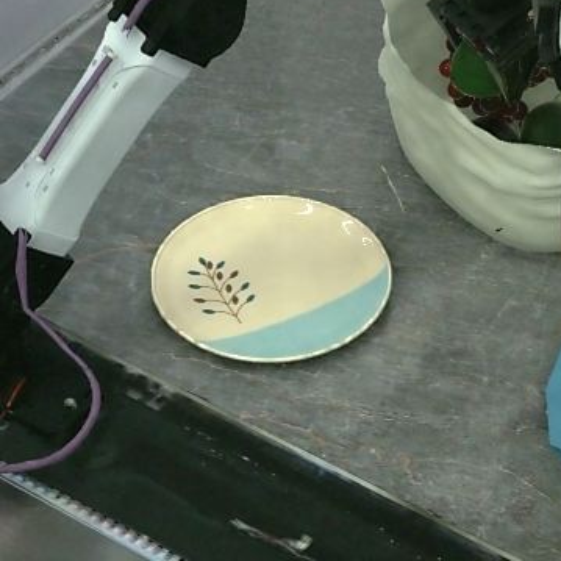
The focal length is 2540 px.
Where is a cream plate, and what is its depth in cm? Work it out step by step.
Location: (228, 302)
Edge pixels: (150, 278), (392, 278)
Apparent span = 392 − 150 = 242 px
Real span ≈ 21.1 cm
Depth = focal length × real span / apparent span = 2540 × 21.1 / 242 = 221.5 cm
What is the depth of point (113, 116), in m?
2.010
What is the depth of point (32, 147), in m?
2.355
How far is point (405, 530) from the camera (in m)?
2.037
